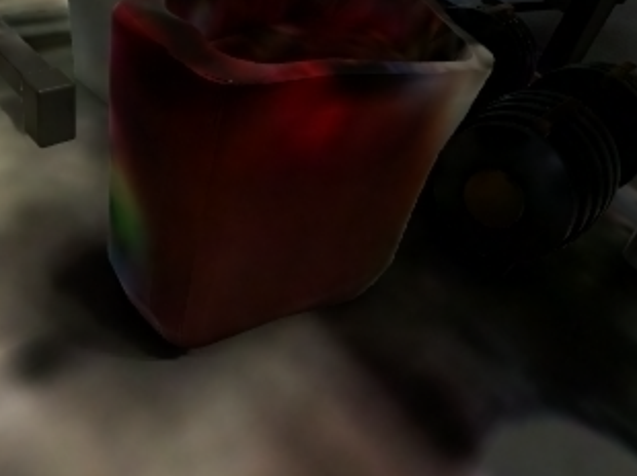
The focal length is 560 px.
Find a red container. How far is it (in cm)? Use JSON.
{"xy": [313, 146], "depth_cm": 40.7}
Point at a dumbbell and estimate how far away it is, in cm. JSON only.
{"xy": [555, 136], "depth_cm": 62.4}
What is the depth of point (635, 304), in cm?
74.7
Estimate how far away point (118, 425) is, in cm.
45.9
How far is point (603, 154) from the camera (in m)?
0.65
